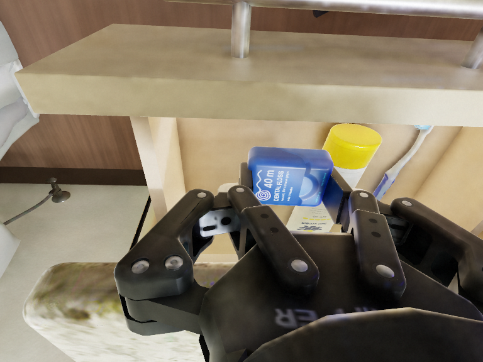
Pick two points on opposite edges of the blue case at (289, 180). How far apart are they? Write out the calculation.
Actual size ~ 3.9 cm
Edge pixels: (288, 205), (291, 147)
Size in pixels = sqrt((291 - 288)**2 + (205 - 147)**2) = 58 px
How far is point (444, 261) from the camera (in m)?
0.11
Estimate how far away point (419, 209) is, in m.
0.12
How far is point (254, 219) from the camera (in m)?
0.10
